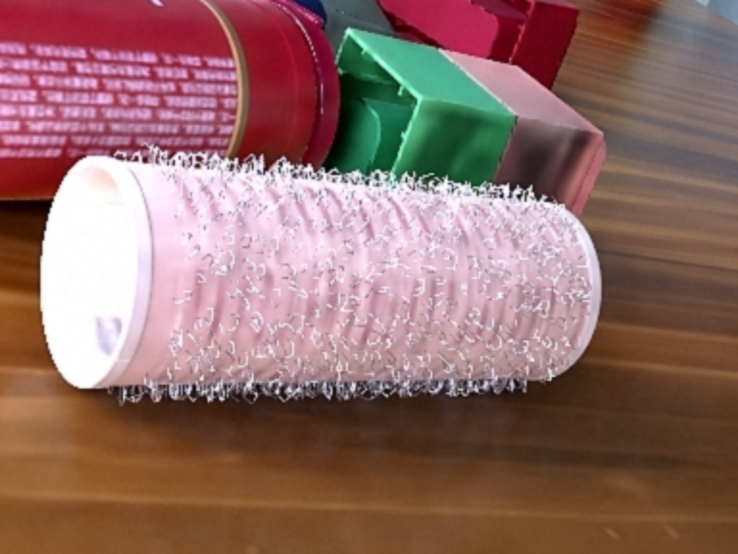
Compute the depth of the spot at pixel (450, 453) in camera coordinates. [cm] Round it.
roughly 17cm

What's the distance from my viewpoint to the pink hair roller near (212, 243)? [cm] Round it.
roughly 14cm

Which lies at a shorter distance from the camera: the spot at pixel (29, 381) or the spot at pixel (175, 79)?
the spot at pixel (29, 381)

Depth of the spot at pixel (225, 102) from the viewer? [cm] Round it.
roughly 19cm

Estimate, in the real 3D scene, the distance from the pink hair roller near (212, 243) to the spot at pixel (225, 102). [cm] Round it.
roughly 6cm

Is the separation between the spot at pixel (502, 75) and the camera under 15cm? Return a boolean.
false

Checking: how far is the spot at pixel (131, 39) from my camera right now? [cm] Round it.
roughly 18cm

